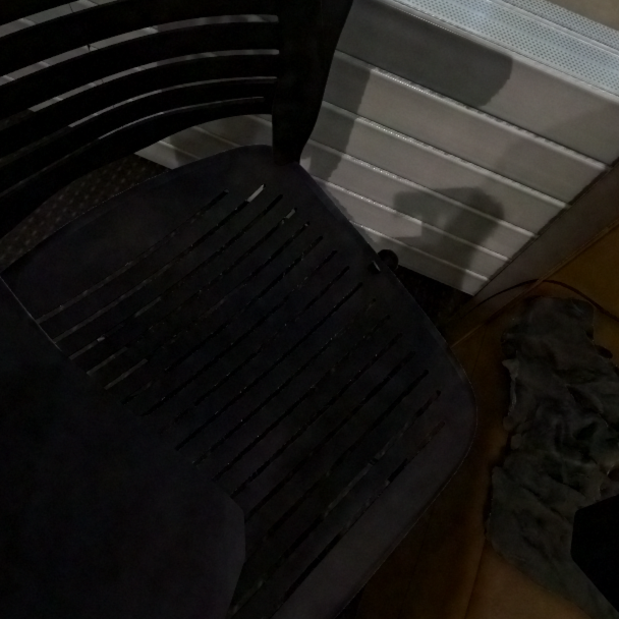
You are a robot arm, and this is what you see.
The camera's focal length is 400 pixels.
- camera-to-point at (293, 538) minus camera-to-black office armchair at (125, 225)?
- roughly -12.5 cm
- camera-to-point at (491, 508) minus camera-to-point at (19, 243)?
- roughly -59.1 cm
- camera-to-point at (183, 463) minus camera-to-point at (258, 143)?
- roughly -67.3 cm
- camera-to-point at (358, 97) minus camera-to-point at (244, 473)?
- roughly 17.7 cm
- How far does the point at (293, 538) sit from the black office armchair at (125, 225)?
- roughly 38.9 cm
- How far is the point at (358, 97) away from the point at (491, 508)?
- roughly 54.1 cm
